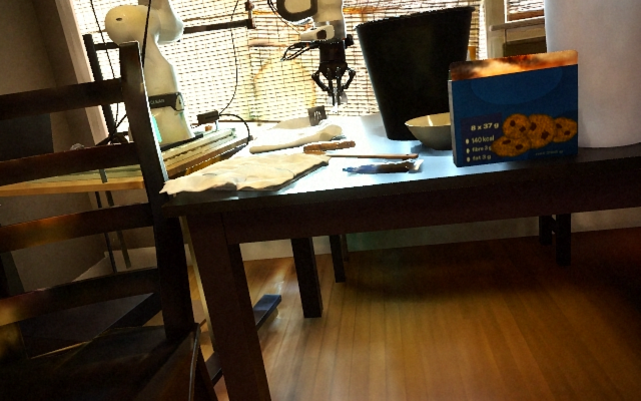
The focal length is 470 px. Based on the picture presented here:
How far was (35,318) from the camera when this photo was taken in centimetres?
177.5

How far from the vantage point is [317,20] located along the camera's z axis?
4.134 ft

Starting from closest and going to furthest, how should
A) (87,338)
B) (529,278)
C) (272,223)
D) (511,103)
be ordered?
(511,103) → (272,223) → (87,338) → (529,278)

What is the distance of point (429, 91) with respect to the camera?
1028 millimetres

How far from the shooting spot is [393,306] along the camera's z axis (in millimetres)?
1858

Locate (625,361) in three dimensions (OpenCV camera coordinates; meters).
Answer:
(0.894, 0.471, 1.374)

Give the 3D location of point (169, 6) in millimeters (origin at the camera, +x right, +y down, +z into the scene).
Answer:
(-429, -551, 1334)

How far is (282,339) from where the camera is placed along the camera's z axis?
5.723 ft

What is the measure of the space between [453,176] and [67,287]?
0.810 meters

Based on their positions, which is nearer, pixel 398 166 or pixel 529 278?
pixel 398 166

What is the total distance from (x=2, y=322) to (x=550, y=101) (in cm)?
112.3

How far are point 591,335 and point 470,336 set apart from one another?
0.374 m

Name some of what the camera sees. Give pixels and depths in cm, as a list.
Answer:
- black chair (165, 347): 95.8 cm
- blue snack packet (381, 167): 82.5 cm
- brown spoon (364, 154): 97.3 cm
- white cloth (272, 178): 82.0 cm
- blue cookie box (523, 124): 76.4 cm

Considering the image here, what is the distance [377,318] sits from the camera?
179.1 centimetres

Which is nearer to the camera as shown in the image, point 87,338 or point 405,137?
point 405,137

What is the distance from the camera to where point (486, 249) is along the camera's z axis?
2238 mm

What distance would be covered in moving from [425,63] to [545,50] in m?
1.362

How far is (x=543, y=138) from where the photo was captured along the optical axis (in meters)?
0.769
